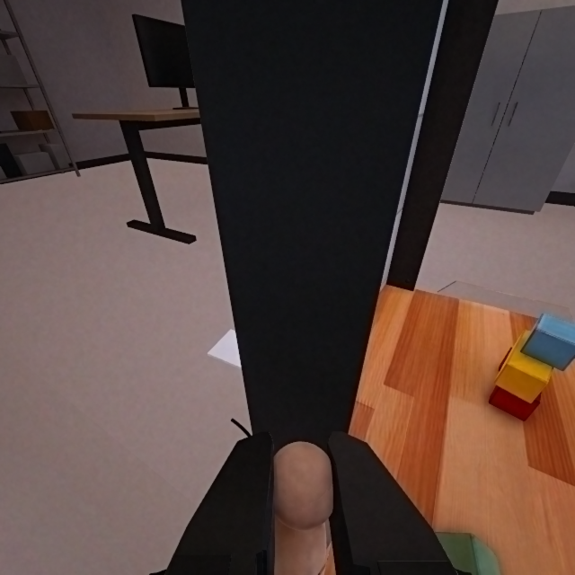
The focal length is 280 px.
Prompt: Depth ordering question: the spot at pixel [452, 139] in front of the spot at pixel [225, 531] relative to the camera?
[1] No [2] Yes
Response: 1

Prompt: Would you say the spot at pixel [447, 113] is behind the blue cube located at [549, 340], depth-wise, from the camera's view?
[1] No [2] Yes
Response: 2

Prompt: Depth check: is the spot at pixel [561, 322] in front of the spot at pixel [418, 337] from the camera's point of view?
[1] Yes [2] No
Response: 1

Prompt: how far away is the yellow block located at [520, 374] from the camera in this shot
[1] 33.8 centimeters [2] 49.6 centimeters [3] 23.0 centimeters
Response: 3

Prompt: What's the depth of the red arch block located at [497, 395] in this frame?
[1] 16.0 centimeters [2] 10.0 centimeters [3] 25.8 centimeters
Response: 3

Prompt: What's the range from the camera to the spot at pixel [490, 426]?
[1] 9.4 centimeters [2] 5.8 centimeters [3] 25.0 centimeters [4] 15.4 centimeters
Response: 3

Prompt: how about the spot at pixel [534, 506], is it farther than 10 centimeters from the camera
[1] Yes [2] No
Response: 1

